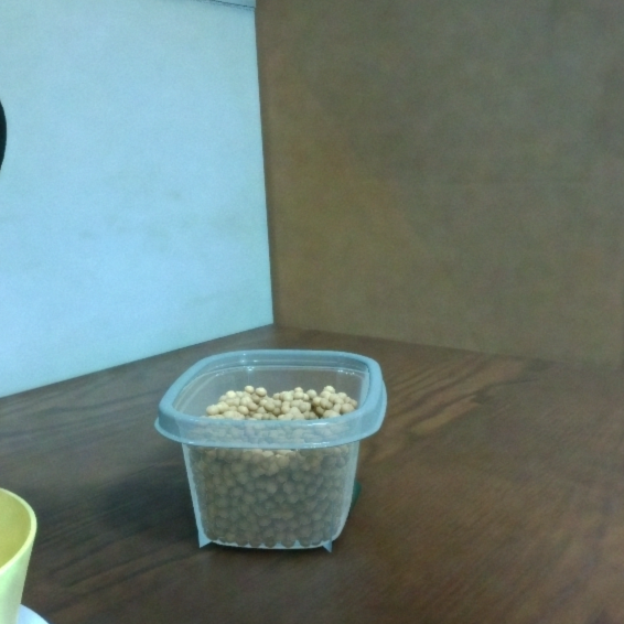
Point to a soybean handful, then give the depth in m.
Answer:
[262,393], 0.563 m

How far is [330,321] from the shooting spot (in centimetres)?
101.5

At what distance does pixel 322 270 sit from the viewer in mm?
1005

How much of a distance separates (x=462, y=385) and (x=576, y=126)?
257mm

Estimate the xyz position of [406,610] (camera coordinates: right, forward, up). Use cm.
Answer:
(4.3, 39.9, -13.5)

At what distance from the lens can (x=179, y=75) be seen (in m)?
0.896

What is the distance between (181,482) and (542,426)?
0.912 feet

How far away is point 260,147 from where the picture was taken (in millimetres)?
1014

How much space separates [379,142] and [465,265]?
157mm

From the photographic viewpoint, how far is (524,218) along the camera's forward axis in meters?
0.854

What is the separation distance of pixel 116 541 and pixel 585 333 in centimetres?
53.3

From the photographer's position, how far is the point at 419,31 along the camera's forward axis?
874 mm

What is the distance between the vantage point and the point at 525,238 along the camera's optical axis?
85.8 cm

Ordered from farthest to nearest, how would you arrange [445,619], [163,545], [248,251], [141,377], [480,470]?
[248,251] > [141,377] > [480,470] > [163,545] > [445,619]

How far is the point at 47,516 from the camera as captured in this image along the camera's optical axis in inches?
19.80

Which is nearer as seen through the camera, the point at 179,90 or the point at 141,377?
the point at 141,377

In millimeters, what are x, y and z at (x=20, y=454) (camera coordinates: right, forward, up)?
(-204, 607, -100)

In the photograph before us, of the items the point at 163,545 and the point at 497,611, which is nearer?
the point at 497,611
